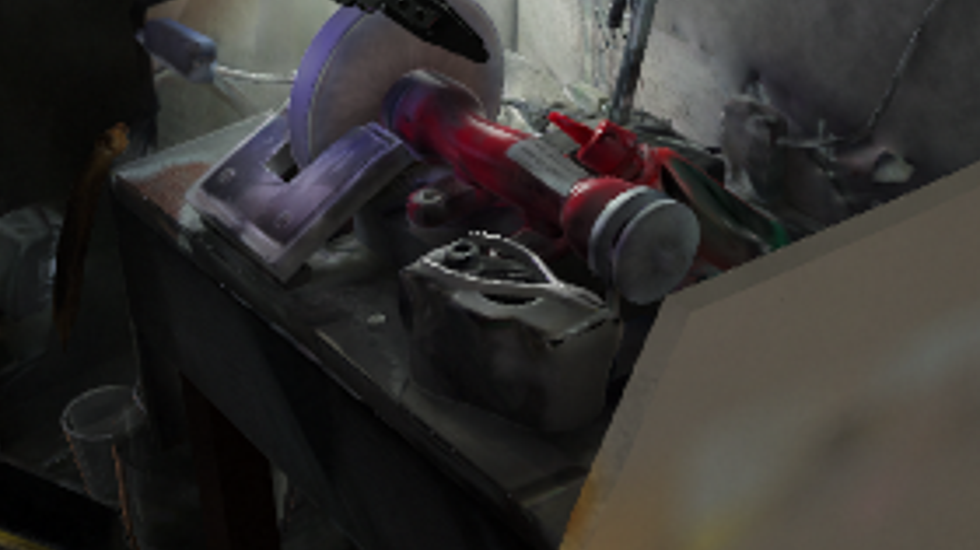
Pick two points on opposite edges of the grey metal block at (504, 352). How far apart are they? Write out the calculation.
Actual span ≈ 10.7 cm
Opposite edges: (403, 326), (605, 378)
Span in pixels = √((605 - 403)² + (378 - 326)²) = 209 px
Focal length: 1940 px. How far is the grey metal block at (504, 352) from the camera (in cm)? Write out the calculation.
Depth = focal length · actual span / span in pixels = 1940 · 10.7 / 209 = 99.3 cm
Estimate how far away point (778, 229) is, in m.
1.05
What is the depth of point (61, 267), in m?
1.24
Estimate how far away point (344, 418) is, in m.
1.06
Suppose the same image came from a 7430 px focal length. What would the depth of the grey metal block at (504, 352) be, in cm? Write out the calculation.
Depth = focal length · actual span / span in pixels = 7430 · 10.7 / 209 = 380.4 cm
